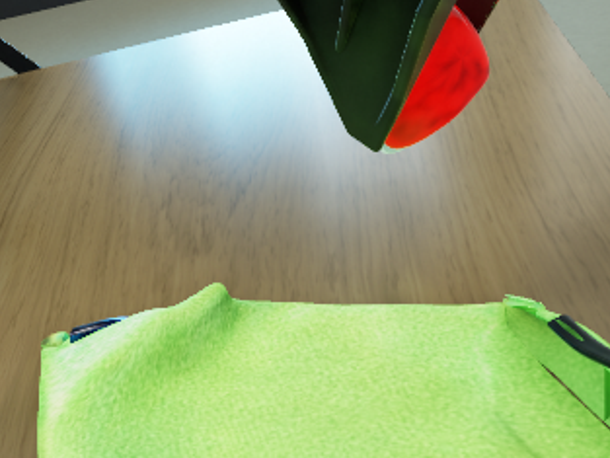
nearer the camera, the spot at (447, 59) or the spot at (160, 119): The spot at (447, 59)
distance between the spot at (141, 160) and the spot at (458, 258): 8.2 inches
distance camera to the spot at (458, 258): 13.4 inches
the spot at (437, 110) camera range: 11.2 inches
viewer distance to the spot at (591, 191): 14.2 inches
